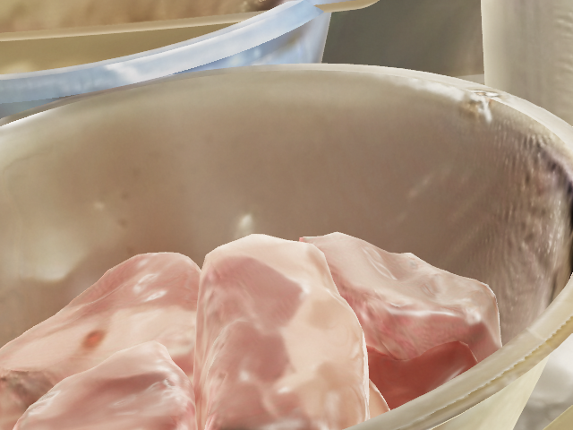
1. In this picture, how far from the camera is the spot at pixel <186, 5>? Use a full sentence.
In this image, the depth of the spot at pixel <186, 5> is roughly 60.5 centimeters.
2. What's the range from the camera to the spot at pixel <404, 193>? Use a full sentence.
In camera coordinates, the spot at pixel <404, 193> has a depth of 53.9 centimeters.
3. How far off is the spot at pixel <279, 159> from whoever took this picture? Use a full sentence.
Seen from the camera, the spot at pixel <279, 159> lies at a depth of 56.3 centimeters.
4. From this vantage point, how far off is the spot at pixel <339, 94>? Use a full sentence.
The camera sees the spot at pixel <339, 94> at a depth of 55.1 centimeters.
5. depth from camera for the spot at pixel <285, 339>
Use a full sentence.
From where the picture was taken, the spot at pixel <285, 339> is about 39.1 centimeters away.
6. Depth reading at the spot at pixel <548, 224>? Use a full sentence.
From where the picture was taken, the spot at pixel <548, 224> is about 47.1 centimeters away.
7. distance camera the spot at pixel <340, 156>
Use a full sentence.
From where the picture was taken, the spot at pixel <340, 156> is about 55.4 centimeters away.
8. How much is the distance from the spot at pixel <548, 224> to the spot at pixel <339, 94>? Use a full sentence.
Measured in 3D, the distance from the spot at pixel <548, 224> to the spot at pixel <339, 94> is 11.2 centimeters.
